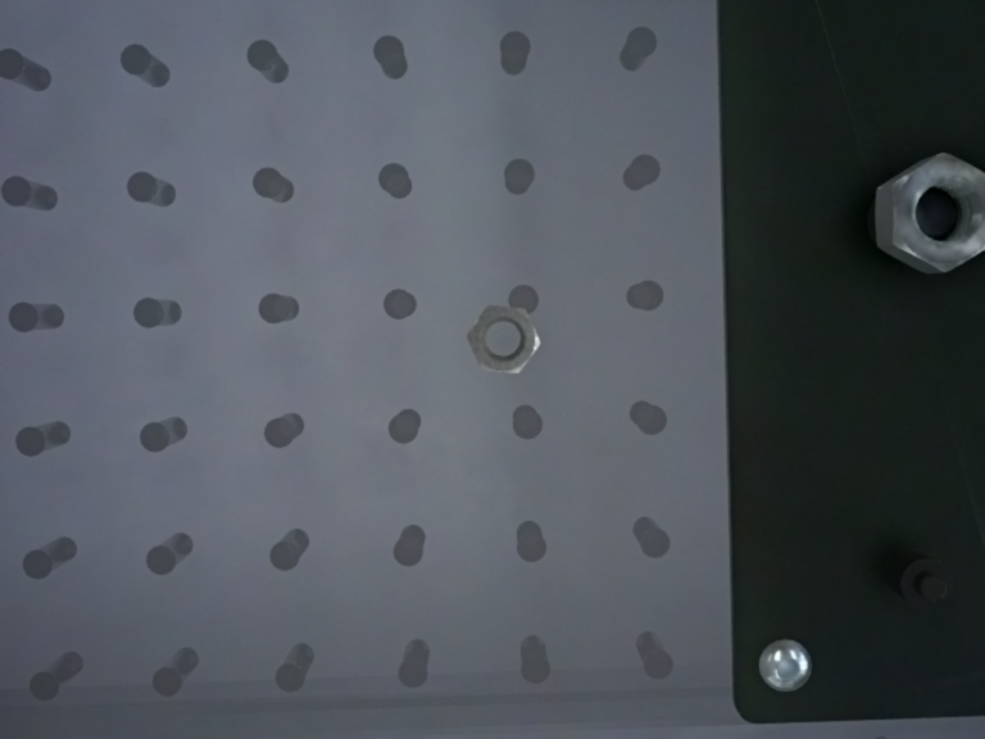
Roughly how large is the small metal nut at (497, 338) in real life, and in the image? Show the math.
True size ≈ 1.4 cm
Endpoints: (467, 335), (539, 343)
Size in pixels = √((539 − 467)² + (343 − 335)²) = 72 px
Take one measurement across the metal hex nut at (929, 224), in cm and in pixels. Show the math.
True size ≈ 2.1 cm
Endpoints: (929, 158), (929, 273)
Size in pixels = 273 − 158 = 115 px
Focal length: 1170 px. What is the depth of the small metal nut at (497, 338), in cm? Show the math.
Distance = focal length × true size ÷ size in pixels = 1170 × 1.4 ÷ 72 = 22.8 cm
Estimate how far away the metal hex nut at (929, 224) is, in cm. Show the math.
Distance = focal length × true size ÷ size in pixels = 1170 × 2.1 ÷ 115 = 21.4 cm
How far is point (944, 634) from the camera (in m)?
0.23
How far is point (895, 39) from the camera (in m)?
0.23
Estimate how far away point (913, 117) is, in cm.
22.9
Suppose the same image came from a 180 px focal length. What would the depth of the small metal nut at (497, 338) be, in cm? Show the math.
Distance = focal length × true size ÷ size in pixels = 180 × 1.4 ÷ 72 = 3.5 cm
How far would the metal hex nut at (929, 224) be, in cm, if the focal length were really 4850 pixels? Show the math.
Distance = focal length × true size ÷ size in pixels = 4850 × 2.1 ÷ 115 = 88.6 cm
